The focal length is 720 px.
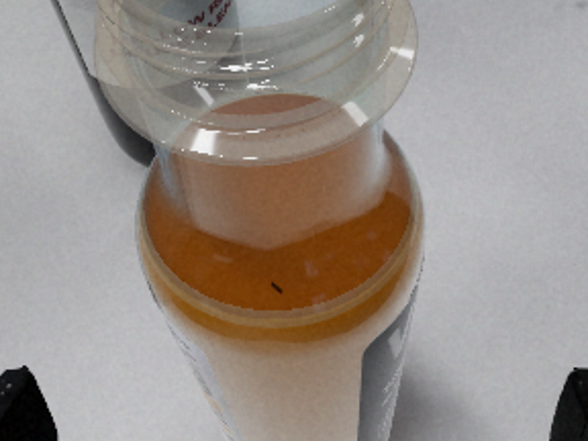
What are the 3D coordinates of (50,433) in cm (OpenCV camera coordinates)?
(-4.8, 4.2, 14.2)

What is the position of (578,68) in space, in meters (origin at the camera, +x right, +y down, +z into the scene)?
(0.129, -0.068, 0.326)

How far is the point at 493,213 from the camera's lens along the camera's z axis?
11.25 inches

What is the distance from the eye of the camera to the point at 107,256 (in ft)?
0.936

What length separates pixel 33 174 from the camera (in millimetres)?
310

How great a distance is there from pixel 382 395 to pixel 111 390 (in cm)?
12.9

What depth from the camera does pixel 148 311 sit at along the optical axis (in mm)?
271

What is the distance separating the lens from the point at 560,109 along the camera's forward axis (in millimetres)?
314

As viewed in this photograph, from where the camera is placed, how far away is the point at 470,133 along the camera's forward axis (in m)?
0.309

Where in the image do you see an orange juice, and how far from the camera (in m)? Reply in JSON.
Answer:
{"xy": [311, 27], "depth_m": 0.077}

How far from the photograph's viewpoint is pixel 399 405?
0.800 ft

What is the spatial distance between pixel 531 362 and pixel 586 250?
2.15 inches

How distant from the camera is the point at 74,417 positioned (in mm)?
249
